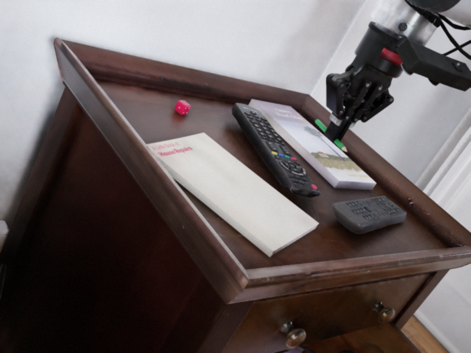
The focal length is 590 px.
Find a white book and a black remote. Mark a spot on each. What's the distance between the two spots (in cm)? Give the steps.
White book: pixel (230, 191), depth ≈ 65.2 cm
Black remote: pixel (277, 150), depth ≈ 77.6 cm
Offset in the image plane ≈ 7.8 cm
Depth offset = 77.6 − 65.2 = 12.4 cm
Total distance = √(offset in the image plane² + depth offset²) = √(7.8² + 12.4²) = 14.6 cm
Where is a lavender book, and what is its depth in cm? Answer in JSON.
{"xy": [310, 142], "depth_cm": 90.6}
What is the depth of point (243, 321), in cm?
58.9
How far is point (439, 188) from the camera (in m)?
1.868
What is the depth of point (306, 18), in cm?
101.2
